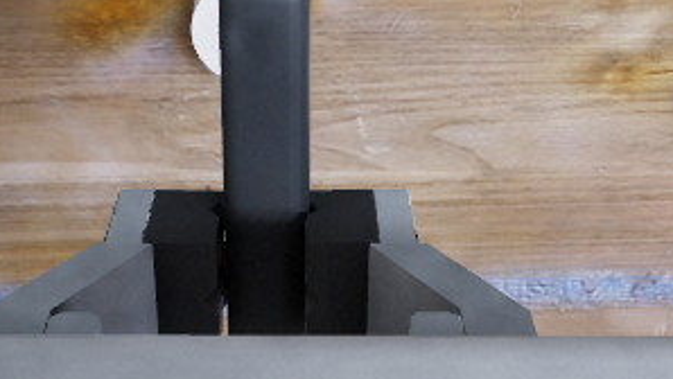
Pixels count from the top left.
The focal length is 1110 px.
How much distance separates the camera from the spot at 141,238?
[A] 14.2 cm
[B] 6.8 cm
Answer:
[A] 14.2 cm
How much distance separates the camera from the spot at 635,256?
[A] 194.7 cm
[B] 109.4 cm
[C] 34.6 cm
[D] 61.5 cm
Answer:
[D] 61.5 cm
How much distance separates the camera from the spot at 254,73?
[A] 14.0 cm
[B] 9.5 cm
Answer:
[A] 14.0 cm
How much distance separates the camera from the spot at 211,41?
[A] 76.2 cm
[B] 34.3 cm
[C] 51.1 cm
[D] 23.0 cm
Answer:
[C] 51.1 cm
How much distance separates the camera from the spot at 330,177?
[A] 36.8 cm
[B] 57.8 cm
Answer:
[B] 57.8 cm
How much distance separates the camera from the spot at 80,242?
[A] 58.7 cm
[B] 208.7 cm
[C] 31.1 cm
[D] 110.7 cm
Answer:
[A] 58.7 cm
